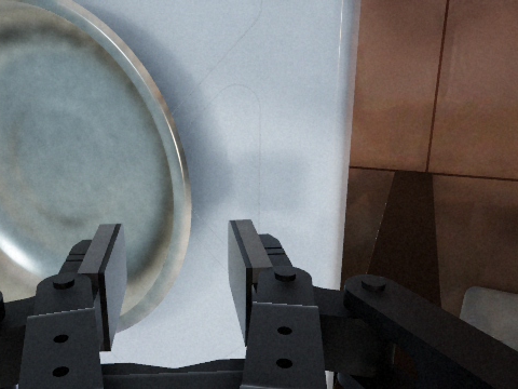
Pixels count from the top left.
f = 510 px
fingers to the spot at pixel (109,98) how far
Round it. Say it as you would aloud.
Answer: eleven centimetres
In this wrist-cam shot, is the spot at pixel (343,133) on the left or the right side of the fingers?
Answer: right
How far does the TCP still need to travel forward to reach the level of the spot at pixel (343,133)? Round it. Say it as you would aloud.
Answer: six centimetres
